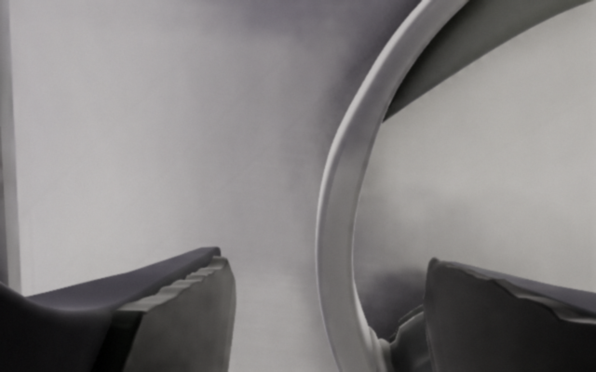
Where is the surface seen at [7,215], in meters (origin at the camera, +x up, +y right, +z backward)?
(-0.010, -0.096, -0.234)

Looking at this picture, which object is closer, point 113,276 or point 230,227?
point 113,276

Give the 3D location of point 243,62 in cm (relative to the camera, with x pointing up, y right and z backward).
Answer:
(3.4, -1.5, -19.4)

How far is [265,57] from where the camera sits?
19.3 cm

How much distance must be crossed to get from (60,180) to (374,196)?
92 mm

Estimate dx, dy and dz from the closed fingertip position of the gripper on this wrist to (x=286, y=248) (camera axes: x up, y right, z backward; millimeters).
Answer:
(-9, -9, -93)

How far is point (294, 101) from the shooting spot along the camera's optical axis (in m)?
0.197

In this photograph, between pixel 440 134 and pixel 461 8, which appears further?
pixel 440 134

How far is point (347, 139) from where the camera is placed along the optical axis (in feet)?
0.502

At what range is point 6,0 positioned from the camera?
8.23 inches

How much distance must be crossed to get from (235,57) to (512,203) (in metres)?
0.091

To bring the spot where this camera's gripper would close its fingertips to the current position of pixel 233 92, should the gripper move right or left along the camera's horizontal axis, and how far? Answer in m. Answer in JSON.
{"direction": "left", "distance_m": 0.023}

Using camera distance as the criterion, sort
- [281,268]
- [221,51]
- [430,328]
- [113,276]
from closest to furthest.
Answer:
[113,276] → [430,328] → [221,51] → [281,268]

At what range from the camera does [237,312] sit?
0.221 m

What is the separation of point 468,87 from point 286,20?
53 mm

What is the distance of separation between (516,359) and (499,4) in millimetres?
95

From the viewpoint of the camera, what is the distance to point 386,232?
0.211 metres

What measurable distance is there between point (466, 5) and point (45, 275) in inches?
5.76

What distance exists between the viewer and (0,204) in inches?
9.10

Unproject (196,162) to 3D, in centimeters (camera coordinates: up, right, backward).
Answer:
(0.7, -2.9, -20.4)

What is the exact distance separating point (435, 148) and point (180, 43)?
0.252 ft

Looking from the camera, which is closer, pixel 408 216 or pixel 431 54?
pixel 431 54

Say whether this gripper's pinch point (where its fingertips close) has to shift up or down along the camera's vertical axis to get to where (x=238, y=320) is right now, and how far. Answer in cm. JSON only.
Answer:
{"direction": "down", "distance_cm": 3.2}

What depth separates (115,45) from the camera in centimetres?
19.2

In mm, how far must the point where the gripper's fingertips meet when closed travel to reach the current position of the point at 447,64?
57

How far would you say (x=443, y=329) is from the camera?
0.365 feet

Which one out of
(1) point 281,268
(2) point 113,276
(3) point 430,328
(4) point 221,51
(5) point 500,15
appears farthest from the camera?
(1) point 281,268
